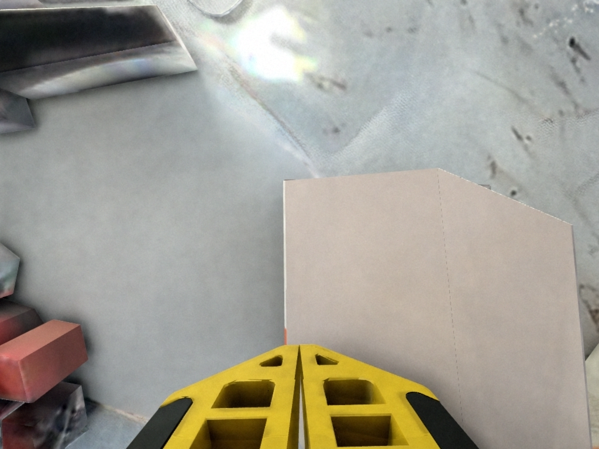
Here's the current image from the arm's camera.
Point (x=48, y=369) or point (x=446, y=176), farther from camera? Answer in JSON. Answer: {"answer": "point (x=48, y=369)"}
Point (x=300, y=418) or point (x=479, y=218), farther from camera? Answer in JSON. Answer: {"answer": "point (x=300, y=418)"}
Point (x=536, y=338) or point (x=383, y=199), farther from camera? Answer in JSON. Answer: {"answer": "point (x=383, y=199)"}
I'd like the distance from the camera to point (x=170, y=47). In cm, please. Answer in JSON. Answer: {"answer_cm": 14.7}
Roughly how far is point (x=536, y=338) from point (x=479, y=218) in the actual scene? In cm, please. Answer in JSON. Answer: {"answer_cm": 2.4}
